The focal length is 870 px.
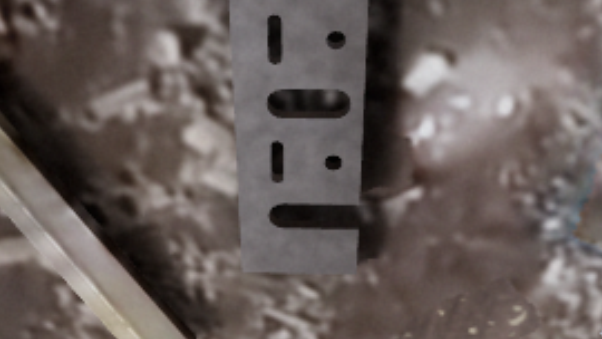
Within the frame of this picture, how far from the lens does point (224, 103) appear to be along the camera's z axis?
169 millimetres

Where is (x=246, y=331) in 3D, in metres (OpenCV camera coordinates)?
(-0.013, 0.038, 0.200)

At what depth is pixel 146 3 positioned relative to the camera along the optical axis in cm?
15.8

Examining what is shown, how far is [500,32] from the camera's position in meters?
0.159

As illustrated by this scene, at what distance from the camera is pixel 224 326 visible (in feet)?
0.654

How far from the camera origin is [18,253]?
0.189 metres

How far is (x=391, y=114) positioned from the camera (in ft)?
0.554

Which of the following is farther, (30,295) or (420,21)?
(30,295)

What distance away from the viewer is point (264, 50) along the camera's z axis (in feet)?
0.520

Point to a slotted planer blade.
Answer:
[317,65]

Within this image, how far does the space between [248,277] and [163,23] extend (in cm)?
6.1

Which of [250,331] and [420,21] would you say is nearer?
[420,21]

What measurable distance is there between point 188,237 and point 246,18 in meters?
0.054

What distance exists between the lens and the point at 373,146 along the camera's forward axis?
17.3 cm

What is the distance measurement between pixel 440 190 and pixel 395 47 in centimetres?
3.3

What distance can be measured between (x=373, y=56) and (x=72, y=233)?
0.238 ft

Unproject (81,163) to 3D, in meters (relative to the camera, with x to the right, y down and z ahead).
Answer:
(-0.045, -0.001, 0.177)
